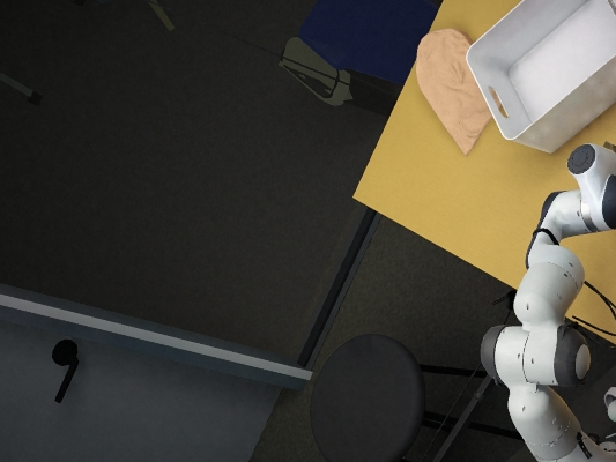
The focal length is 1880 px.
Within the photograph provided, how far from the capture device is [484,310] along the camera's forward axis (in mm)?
5785

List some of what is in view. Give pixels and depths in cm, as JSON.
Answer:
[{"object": "white plastic bin", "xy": [526, 67], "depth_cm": 457.7}, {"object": "stool", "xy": [381, 414], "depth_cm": 514.3}]

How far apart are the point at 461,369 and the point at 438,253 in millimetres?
555

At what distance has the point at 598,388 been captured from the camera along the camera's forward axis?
4324 mm

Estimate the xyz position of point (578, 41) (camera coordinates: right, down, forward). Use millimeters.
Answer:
(646, -454, 4487)

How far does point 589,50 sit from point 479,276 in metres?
1.493

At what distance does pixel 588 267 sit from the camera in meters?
4.323

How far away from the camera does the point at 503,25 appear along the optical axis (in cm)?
447.2

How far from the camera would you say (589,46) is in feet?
14.631

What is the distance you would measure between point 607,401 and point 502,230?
519mm

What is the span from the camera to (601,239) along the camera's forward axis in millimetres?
4316

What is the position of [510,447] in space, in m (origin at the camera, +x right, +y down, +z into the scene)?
(0.604, 0.647, 5.605)

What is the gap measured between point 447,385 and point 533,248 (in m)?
2.044

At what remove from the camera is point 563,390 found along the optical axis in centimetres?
552.1

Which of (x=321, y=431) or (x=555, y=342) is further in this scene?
(x=321, y=431)

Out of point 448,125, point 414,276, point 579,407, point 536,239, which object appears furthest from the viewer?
point 414,276

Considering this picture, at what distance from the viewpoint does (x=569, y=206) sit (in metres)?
3.901

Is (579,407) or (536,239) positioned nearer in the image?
(536,239)
